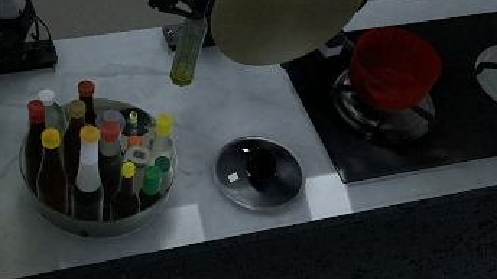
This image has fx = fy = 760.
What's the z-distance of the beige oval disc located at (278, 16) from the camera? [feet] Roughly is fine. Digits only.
3

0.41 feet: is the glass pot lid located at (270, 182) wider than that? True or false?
True

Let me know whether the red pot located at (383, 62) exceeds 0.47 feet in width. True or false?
True

